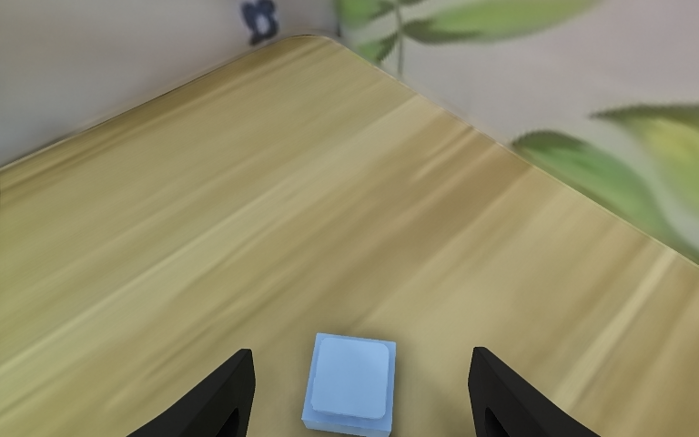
1. Tell me the along-axis distance from the gripper's tips to pixel x=172, y=196.
About 123 millimeters.
2. What direction, left or right, puts the gripper in line with pixel x=462, y=281?
Right.
3. my fingertips and the light blue square brick seen at x=365, y=407, less than 18 millimeters apart?
No.
